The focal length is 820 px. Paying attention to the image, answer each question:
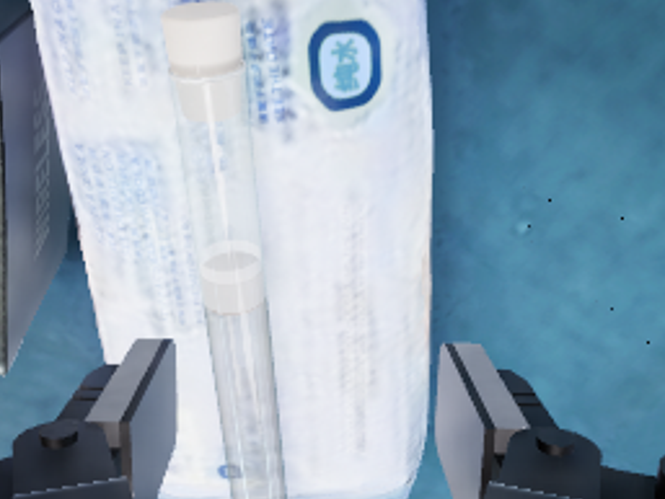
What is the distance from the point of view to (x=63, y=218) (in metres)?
0.302

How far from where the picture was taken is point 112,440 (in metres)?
0.117

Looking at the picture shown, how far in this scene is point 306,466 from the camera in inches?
11.92

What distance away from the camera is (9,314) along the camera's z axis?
0.804 feet

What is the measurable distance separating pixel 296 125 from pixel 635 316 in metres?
0.184

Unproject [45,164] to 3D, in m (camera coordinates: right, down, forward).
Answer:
(-0.093, -0.028, 0.263)

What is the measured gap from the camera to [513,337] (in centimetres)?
34.6

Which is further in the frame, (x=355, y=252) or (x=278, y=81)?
(x=355, y=252)

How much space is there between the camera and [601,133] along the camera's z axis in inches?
11.86

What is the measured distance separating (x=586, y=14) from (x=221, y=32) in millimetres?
139

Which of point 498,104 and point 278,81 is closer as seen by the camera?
point 278,81

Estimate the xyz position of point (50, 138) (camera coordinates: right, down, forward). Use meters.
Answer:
(-0.092, -0.036, 0.267)

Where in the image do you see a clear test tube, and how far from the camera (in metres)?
(241, 381), 0.255 metres

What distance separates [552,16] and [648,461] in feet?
0.711

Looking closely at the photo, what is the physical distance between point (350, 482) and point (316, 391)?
5.2 centimetres

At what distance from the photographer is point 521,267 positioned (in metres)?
0.329

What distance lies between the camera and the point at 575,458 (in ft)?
0.354
